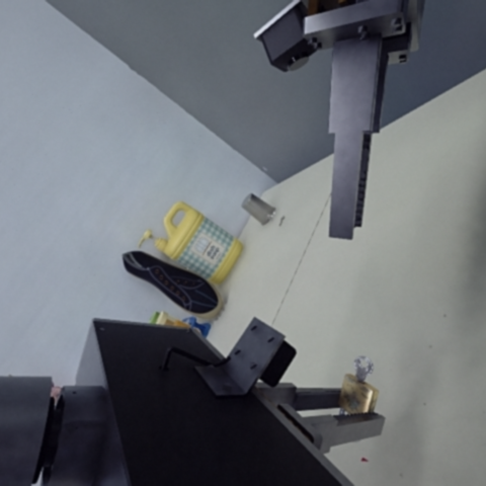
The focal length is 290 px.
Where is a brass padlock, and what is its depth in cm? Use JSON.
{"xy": [353, 387], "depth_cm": 21.2}
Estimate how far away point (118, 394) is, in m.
0.118
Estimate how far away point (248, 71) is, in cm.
92.2
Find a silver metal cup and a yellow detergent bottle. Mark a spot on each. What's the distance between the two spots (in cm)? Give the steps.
Silver metal cup: pixel (265, 215), depth ≈ 77.6 cm
Yellow detergent bottle: pixel (186, 241), depth ≈ 76.6 cm
Difference across the image ≈ 22.0 cm
Depth difference = 77.6 - 76.6 = 1.0 cm
Total distance = √(difference across the image² + depth difference²) = √(22.0² + 1.0²) = 22.0 cm
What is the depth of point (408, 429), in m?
0.243
